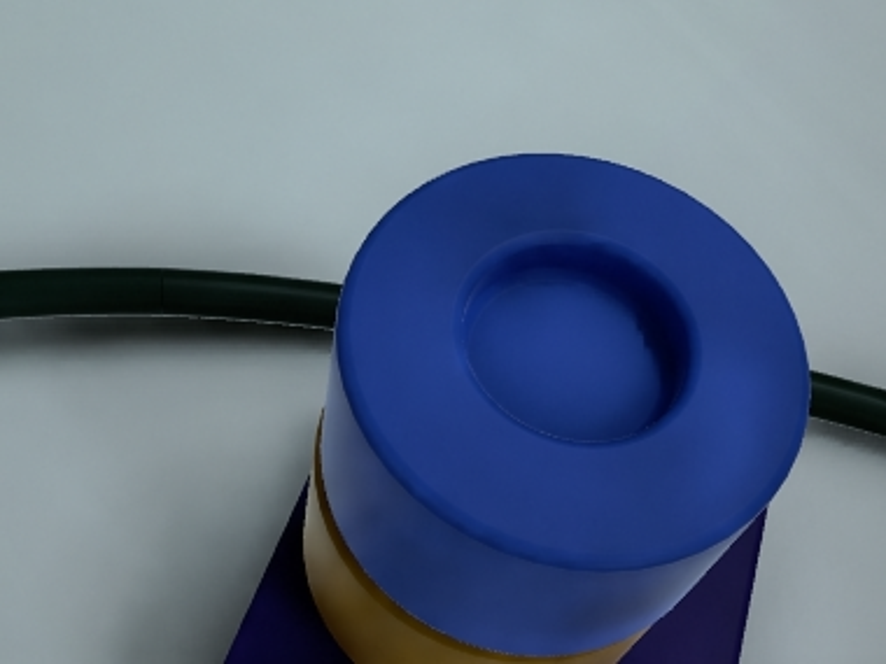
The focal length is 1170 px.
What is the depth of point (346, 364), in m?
0.09
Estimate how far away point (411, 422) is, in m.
0.09
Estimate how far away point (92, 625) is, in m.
0.15
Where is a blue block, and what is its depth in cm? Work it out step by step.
Position in the image: (609, 336)
Opposite edges: (374, 580), (712, 210)
Span in pixels = √((712 - 374)² + (580 - 210)²) = 501 px
True span ≈ 4.4 cm
Depth = focal length × true span / span in pixels = 1170 × 4.4 / 501 = 10.3 cm
